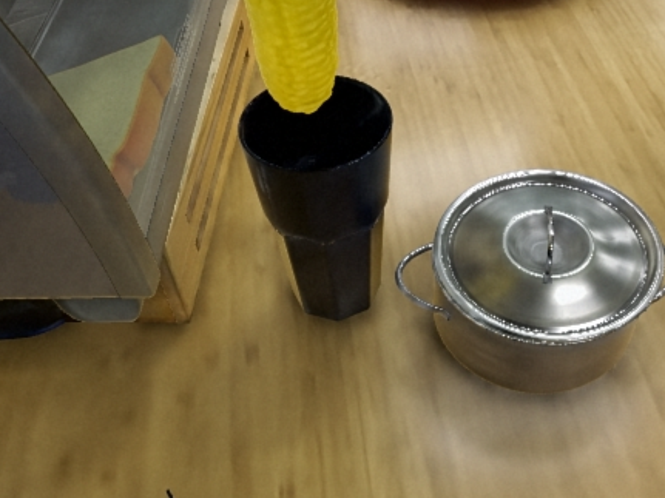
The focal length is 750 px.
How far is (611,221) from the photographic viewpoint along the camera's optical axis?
1.336ft

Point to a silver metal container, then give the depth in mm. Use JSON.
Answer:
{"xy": [540, 364], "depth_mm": 374}

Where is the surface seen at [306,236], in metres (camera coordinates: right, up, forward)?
(-0.013, 0.006, 0.387)

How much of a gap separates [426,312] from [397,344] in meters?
0.029

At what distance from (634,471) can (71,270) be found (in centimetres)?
29.7

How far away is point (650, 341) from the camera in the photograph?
422 mm

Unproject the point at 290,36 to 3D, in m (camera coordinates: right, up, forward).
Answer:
(-0.017, 0.090, 0.321)

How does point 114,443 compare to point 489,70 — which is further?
point 489,70

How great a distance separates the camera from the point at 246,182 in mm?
543

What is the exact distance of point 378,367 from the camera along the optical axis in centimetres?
42.7

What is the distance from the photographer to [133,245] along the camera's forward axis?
14.27 inches

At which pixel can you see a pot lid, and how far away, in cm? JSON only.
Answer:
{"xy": [534, 242], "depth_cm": 40.7}

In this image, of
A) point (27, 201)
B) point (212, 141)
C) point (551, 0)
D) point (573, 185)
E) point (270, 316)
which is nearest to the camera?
point (27, 201)

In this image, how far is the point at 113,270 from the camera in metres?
0.367

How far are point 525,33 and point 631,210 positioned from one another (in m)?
0.285

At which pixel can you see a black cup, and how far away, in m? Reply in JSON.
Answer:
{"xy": [346, 198], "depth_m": 0.366}

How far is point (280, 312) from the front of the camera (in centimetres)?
46.0

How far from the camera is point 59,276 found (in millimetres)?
374

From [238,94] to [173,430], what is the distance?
0.919 feet

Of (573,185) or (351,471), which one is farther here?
(573,185)
